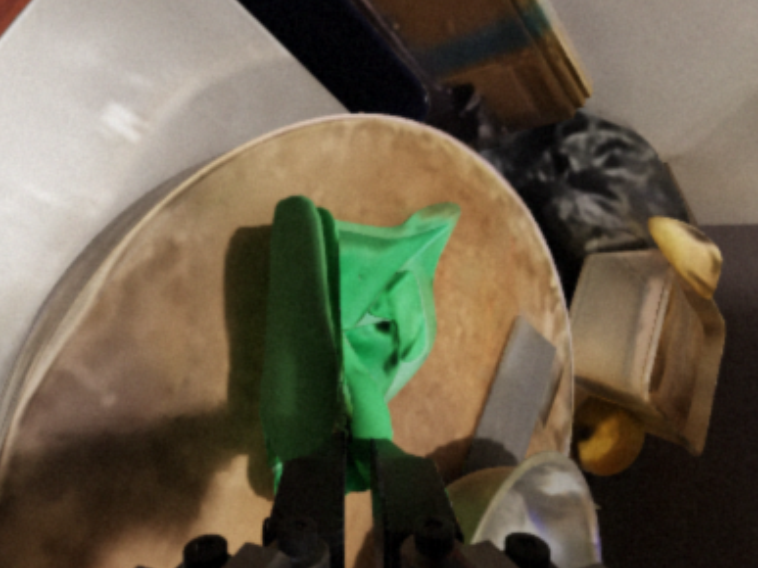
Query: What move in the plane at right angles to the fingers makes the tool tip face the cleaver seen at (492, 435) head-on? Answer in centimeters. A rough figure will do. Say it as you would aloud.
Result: right: ten centimetres / down: nine centimetres
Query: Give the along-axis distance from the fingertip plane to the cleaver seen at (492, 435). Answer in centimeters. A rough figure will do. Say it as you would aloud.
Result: twenty centimetres
